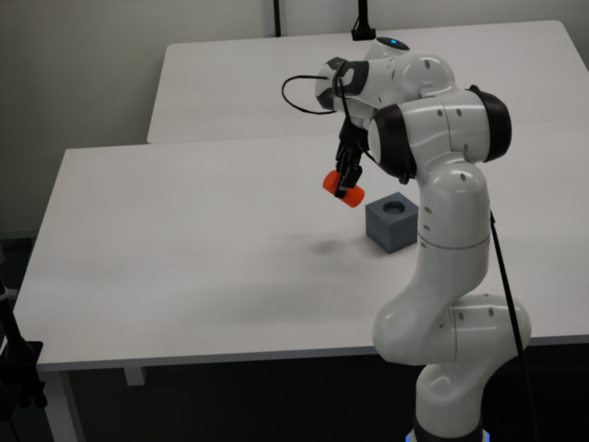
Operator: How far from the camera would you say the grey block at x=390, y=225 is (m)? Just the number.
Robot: 2.14
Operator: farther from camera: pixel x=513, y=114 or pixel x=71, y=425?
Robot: pixel x=513, y=114
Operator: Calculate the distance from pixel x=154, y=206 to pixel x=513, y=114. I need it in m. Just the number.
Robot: 0.96
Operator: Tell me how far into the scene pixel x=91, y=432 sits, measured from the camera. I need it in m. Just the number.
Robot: 2.85
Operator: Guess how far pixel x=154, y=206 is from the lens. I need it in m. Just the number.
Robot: 2.39
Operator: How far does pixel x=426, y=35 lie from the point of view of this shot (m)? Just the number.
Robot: 3.04
